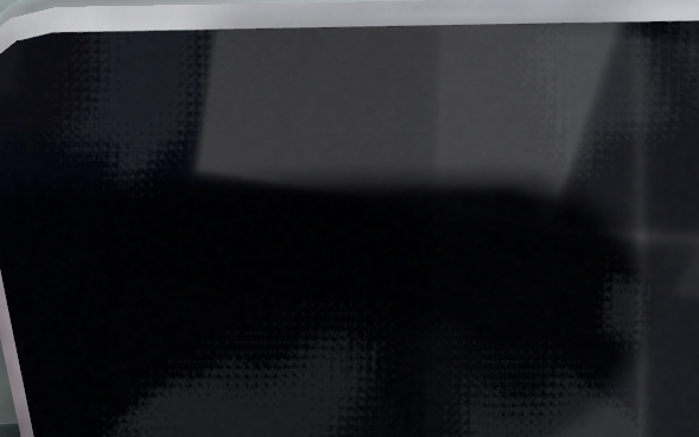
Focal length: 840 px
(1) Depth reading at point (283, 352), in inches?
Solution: 3.3 inches
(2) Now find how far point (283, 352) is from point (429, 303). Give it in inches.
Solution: 0.6 inches
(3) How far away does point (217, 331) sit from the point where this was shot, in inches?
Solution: 3.2 inches
